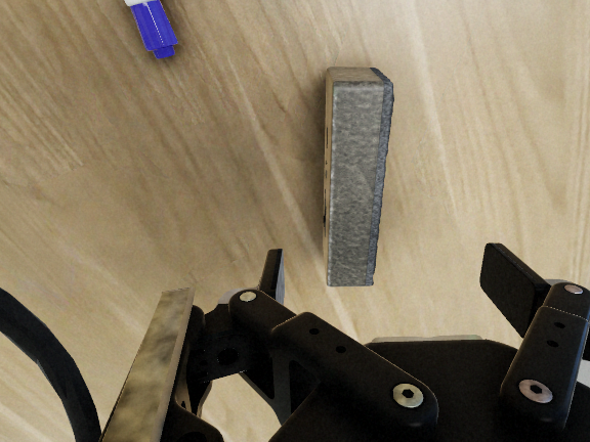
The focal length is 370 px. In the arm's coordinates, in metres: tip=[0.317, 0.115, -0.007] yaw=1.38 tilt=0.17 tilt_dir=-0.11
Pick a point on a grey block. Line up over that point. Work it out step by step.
Grey block: pixel (351, 122)
Going straight down, the gripper lands at: (365, 210)
Offset right in the image ~ -0.010 m
Offset up in the image ~ 0.050 m
Image right, in the arm's axes = (cos(yaw), sin(yaw)) = (cos(1.38), sin(1.38)) = (0.190, 0.982)
Image up, in the arm's axes = (-sin(yaw), cos(yaw)) = (-0.982, 0.190)
Move = offset right * image right + offset up * image up = -0.010 * (0.190, 0.982) + 0.050 * (-0.982, 0.190) = (-0.051, 0.000) m
Target = tip + move = (0.317, 0.115) + (-0.051, 0.000) = (0.266, 0.115) m
Distance to move = sqrt((-0.051)**2 + 0.000**2) = 0.051 m
Lined up before moving (within 0.02 m)? 0.051 >= 0.02, so no
